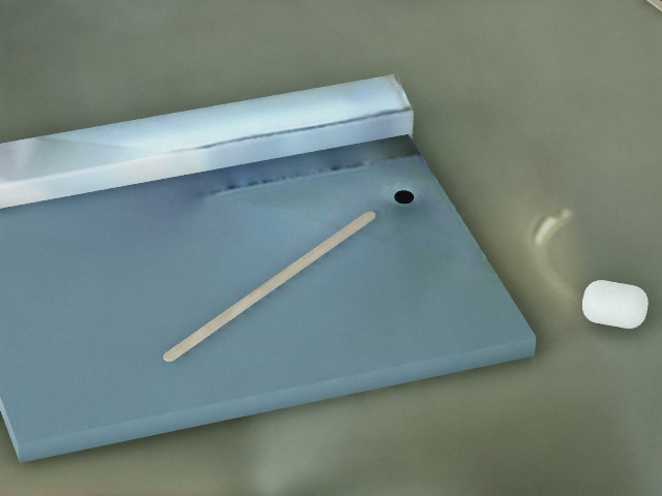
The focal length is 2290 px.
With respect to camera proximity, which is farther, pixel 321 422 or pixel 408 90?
pixel 408 90

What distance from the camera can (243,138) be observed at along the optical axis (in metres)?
1.127

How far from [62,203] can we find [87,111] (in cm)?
8.9

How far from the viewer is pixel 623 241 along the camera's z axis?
1.116m

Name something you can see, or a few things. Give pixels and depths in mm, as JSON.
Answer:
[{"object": "wooden stirrer", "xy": [352, 227], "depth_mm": 1098}, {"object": "blue-grey rectangular slab", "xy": [111, 215], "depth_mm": 1104}]

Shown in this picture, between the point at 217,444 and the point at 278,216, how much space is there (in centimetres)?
14.2

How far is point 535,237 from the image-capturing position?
1117mm

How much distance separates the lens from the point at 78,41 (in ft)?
4.028

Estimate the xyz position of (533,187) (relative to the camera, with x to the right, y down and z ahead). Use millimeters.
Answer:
(101, -30, 1145)

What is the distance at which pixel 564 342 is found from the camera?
1062 mm

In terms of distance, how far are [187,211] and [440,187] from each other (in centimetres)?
12.4

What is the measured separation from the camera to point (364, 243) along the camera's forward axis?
1.092 metres

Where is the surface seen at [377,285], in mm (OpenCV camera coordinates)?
(22, 18, 1070)

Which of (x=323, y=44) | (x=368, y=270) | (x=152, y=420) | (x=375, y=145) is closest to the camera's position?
(x=152, y=420)

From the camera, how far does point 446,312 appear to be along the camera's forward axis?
1.057 metres

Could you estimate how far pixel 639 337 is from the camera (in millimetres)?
1066

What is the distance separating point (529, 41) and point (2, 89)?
0.927ft
